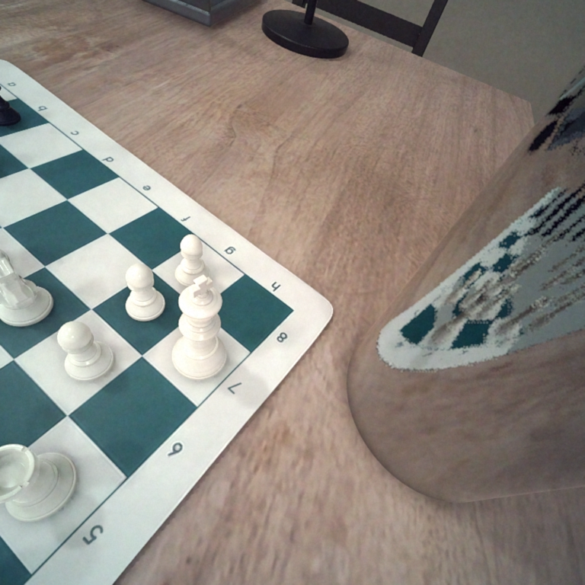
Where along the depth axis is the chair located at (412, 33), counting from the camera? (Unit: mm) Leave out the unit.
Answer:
978
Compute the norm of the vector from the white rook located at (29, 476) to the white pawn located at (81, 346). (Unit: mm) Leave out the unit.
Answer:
49
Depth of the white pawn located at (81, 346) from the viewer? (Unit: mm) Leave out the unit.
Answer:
142
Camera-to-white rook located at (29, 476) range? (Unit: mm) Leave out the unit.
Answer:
108
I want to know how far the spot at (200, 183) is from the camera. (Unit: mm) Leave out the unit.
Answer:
259
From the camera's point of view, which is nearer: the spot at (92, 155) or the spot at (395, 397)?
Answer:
spot at (395, 397)
